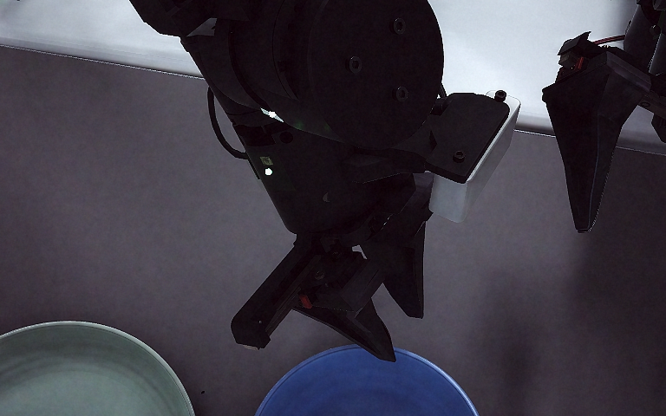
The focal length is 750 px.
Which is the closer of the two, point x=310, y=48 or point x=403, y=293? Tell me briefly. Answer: Between point x=310, y=48 and point x=403, y=293, the one closer to the camera is point x=310, y=48.
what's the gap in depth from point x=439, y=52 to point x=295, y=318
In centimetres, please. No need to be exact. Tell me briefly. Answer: Point x=295, y=318 is more remote from the camera than point x=439, y=52 by 24 cm.
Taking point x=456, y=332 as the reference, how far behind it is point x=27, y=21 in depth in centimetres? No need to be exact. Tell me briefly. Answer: Behind point x=456, y=332, at a greater camera distance, sits point x=27, y=21, by 17 cm.
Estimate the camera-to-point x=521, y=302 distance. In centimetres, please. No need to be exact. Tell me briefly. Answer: Seen from the camera, point x=521, y=302 lies at a depth of 51 cm.
